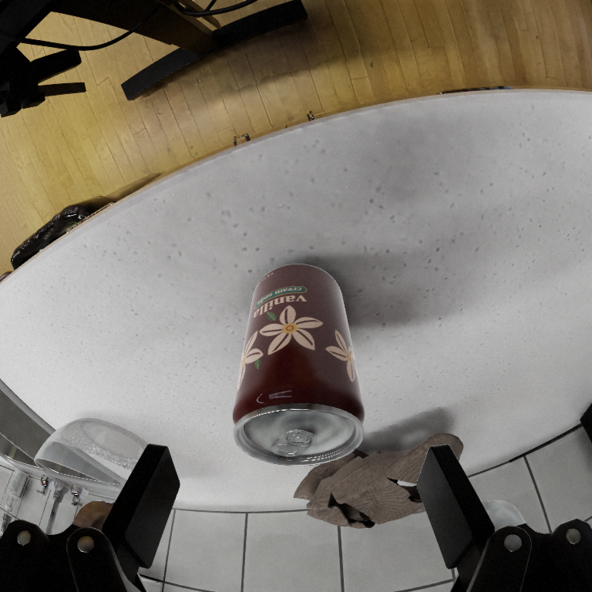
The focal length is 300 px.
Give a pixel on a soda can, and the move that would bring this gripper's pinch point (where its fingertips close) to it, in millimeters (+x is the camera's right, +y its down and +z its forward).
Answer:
(296,422), offset (-1, -6, 11)

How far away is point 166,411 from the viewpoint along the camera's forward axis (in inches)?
11.39

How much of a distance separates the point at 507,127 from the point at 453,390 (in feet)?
0.803

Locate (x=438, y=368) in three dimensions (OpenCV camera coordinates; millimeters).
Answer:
(129, 65, 247)

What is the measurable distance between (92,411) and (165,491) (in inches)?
12.94

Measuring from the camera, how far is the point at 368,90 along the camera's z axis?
0.793 metres

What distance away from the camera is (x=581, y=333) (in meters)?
0.231

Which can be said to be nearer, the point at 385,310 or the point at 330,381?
the point at 330,381

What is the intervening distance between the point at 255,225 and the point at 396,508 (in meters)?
0.289

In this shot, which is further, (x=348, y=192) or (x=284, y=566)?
(x=284, y=566)

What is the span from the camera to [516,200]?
155 millimetres

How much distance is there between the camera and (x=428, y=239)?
174 millimetres

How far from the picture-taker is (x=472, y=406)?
0.293 metres

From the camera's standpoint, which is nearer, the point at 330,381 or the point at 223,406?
the point at 330,381

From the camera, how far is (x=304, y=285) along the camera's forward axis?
0.157 meters

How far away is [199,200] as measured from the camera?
0.160 meters

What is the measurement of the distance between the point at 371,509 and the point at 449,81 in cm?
115.0

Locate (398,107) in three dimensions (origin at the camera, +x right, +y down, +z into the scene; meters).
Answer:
(0.053, -0.097, 0.129)
